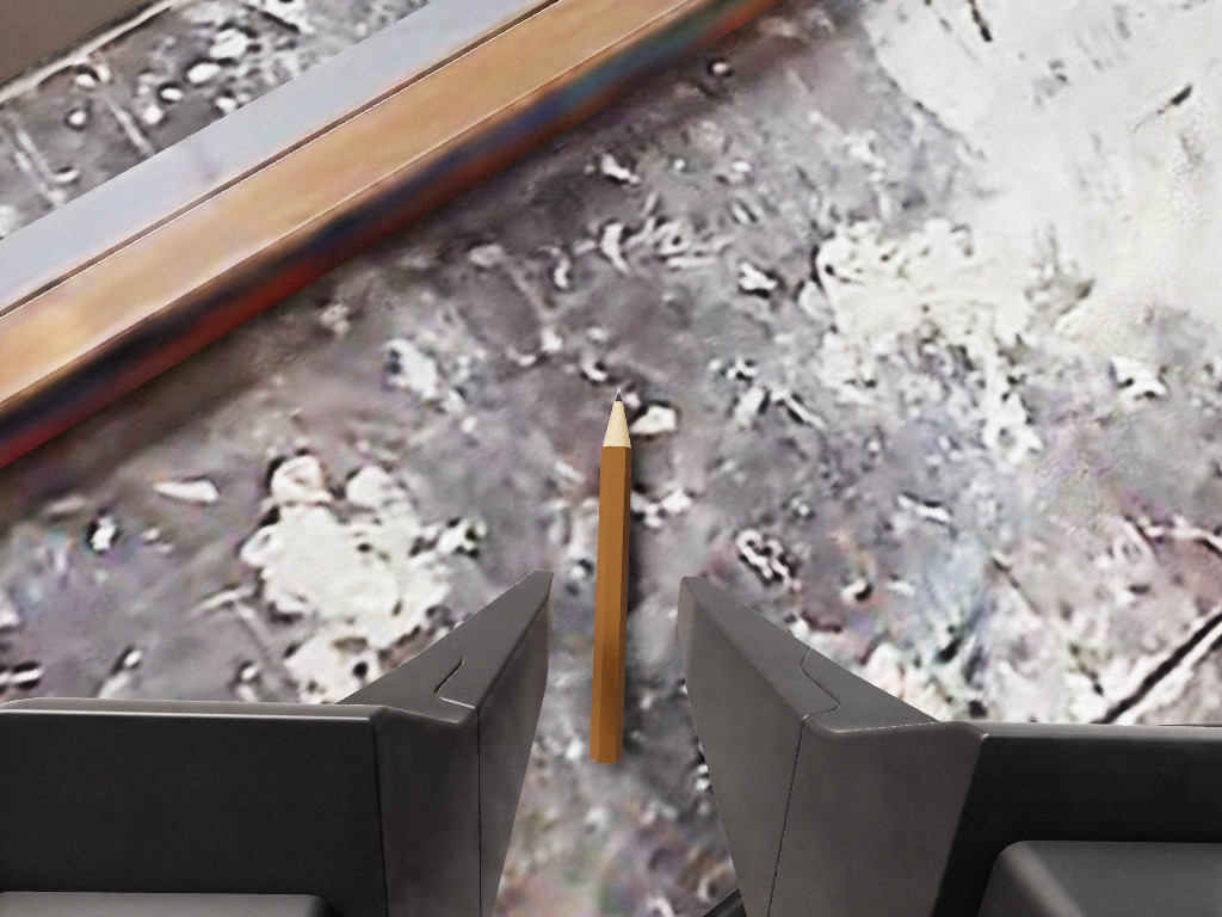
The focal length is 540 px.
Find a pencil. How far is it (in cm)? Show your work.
Pixel: (621, 474)
Edges: (605, 762), (619, 390)
Size in pixels = √((619 - 605)² + (762 - 390)²) = 372 px
True size ≈ 8.4 cm
Distance from the camera = focal length × true size / size in pixels = 540 × 8.4 / 372 = 12.2 cm
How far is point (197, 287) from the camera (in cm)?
11.4
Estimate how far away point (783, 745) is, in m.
0.063
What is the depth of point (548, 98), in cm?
12.7
